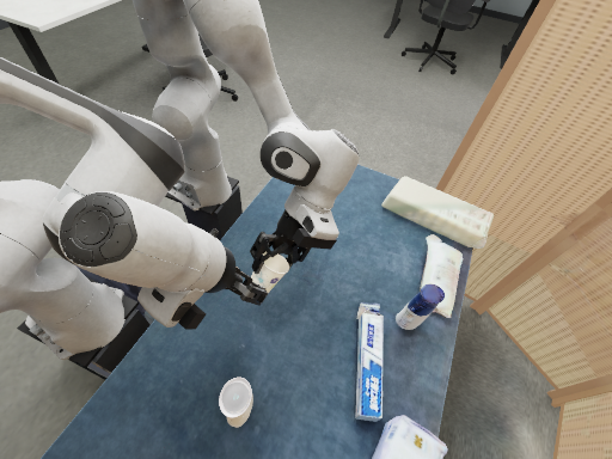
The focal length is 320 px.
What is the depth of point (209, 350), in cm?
75.9
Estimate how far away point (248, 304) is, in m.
0.839
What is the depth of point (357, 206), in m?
1.085
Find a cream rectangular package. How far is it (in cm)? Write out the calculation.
Pixel: (467, 231)
Endpoints: (391, 191), (487, 233)
Span in the image = sqrt((487 - 391)^2 + (233 - 191)^2) = 105 px
Real span ≈ 31.4 cm
Depth = focal length * real span / span in the image = 320 * 31.4 / 105 = 95.7 cm
